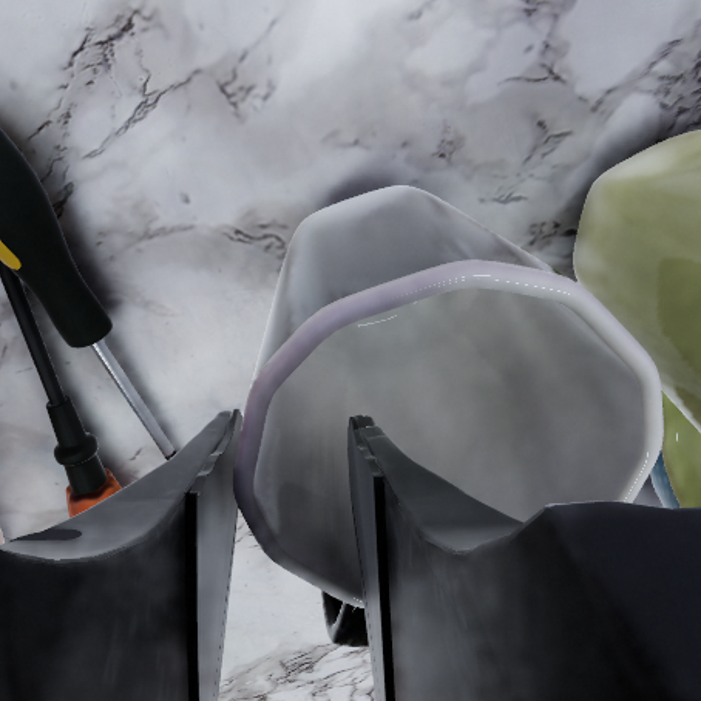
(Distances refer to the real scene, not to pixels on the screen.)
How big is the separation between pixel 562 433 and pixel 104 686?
0.115 metres

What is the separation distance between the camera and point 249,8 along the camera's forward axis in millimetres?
167

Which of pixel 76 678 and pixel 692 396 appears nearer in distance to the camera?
pixel 76 678

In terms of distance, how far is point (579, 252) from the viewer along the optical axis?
0.202m

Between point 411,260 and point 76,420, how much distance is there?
0.570 ft

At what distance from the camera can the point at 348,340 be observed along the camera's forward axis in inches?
8.19

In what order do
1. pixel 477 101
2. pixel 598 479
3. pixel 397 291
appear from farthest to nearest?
1. pixel 477 101
2. pixel 598 479
3. pixel 397 291

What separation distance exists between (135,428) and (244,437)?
151 millimetres

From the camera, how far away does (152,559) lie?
7.2 cm

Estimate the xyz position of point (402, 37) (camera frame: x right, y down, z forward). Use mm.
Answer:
(16, -98, 176)

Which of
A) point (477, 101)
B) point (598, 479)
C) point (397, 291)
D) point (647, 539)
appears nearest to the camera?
point (647, 539)

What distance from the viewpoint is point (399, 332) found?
21.1cm

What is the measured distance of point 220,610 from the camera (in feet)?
0.372

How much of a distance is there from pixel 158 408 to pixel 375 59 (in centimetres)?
15.6

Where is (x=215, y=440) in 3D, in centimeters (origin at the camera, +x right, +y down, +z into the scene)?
(-2.9, 1.9, 11.8)

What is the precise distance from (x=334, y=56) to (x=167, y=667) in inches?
6.66

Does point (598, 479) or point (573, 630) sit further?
point (598, 479)

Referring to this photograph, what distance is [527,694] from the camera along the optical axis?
42mm

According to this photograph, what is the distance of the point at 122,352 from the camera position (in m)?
0.218

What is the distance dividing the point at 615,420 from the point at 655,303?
44 millimetres

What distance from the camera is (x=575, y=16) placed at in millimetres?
178

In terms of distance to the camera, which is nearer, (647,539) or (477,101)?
(647,539)

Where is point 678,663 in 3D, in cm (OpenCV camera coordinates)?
(1.6, 1.6, 3.0)
